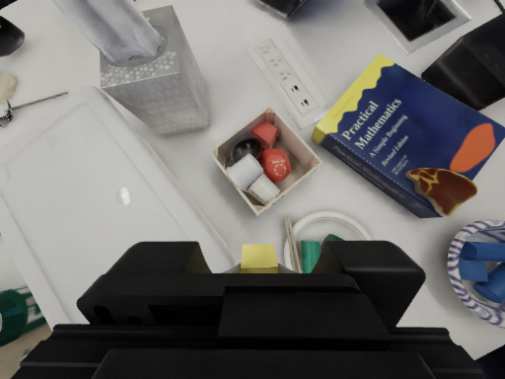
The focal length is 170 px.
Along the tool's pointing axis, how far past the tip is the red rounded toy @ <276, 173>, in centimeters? 15.5
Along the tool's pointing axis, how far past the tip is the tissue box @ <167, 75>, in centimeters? 15.1
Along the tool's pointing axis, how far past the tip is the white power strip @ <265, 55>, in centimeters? 34.8
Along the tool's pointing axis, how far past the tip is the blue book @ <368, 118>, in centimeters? 20.4
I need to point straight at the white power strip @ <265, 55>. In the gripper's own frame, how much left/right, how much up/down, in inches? right 0.7; up 9.3
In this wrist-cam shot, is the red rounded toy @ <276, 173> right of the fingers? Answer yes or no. yes
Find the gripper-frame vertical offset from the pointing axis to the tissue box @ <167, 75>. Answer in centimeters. up 16.8
